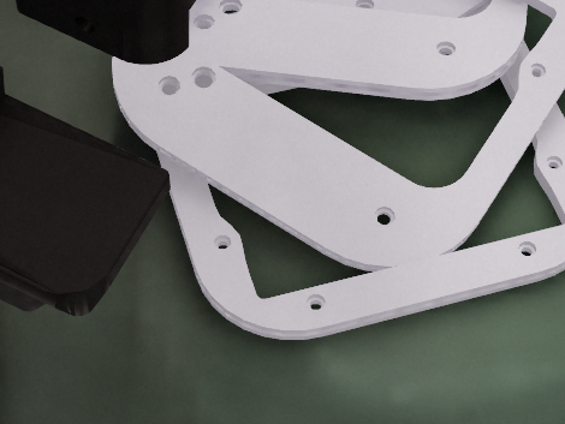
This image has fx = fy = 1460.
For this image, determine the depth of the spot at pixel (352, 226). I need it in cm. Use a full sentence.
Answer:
Measured from the camera, the spot at pixel (352, 226) is 30.2 cm away.
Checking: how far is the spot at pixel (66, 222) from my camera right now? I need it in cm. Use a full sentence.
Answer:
The spot at pixel (66, 222) appears at a camera distance of 16.8 cm.
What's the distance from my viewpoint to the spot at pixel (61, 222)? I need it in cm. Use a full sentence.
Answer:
The estimated depth of the spot at pixel (61, 222) from the camera is 16.8 cm.
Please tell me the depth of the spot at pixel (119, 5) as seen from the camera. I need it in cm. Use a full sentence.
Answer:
The camera sees the spot at pixel (119, 5) at a depth of 15.0 cm.
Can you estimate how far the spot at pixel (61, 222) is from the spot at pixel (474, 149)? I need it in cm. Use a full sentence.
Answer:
The real-world distance between the spot at pixel (474, 149) and the spot at pixel (61, 222) is approximately 16.9 cm.
